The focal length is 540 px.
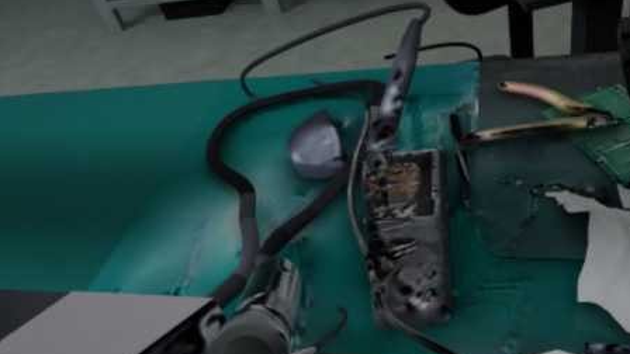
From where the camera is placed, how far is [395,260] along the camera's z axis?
0.373 metres

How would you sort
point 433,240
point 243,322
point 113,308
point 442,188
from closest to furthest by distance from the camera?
point 243,322
point 113,308
point 433,240
point 442,188

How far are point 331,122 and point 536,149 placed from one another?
7.37 inches

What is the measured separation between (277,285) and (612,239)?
0.721 ft

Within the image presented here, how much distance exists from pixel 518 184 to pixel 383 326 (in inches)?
6.08

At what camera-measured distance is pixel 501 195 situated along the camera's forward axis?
0.406 meters

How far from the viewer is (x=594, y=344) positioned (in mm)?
300

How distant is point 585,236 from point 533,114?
0.470ft

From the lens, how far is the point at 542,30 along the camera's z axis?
2069 millimetres

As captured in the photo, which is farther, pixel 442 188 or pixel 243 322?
pixel 442 188

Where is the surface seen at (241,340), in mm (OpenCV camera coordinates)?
(-26, 60, 205)

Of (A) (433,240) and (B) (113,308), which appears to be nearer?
(B) (113,308)

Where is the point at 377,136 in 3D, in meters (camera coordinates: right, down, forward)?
(0.044, -0.028, 0.368)

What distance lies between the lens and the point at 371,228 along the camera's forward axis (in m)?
0.400

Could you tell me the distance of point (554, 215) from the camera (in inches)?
14.93

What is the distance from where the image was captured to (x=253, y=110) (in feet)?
1.911

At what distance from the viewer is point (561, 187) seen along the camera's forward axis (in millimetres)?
396
